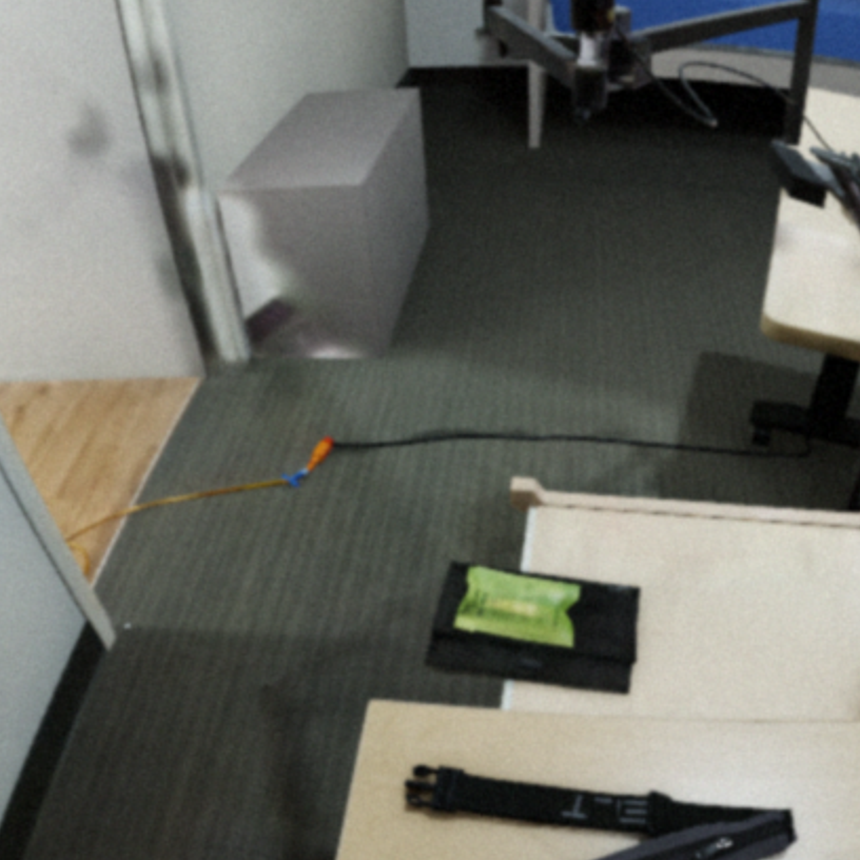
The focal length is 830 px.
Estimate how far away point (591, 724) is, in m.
0.547
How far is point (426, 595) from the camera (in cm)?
160.4
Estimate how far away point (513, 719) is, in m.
0.552
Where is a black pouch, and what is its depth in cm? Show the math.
Pixel: (603, 671)
Edges: (434, 615), (636, 643)
Span in pixels = √((636 - 434)² + (643 - 615)²) = 204 px
True span ≈ 17.0 cm
Depth = focal length × true span / span in pixels = 830 × 17.0 / 204 = 69.2 cm
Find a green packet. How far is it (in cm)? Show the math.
Pixel: (532, 616)
Edges: (463, 597), (566, 613)
Span in pixels = √((566 - 463)² + (613 - 597)²) = 104 px
True span ≈ 8.7 cm
Depth = focal length × true span / span in pixels = 830 × 8.7 / 104 = 69.4 cm
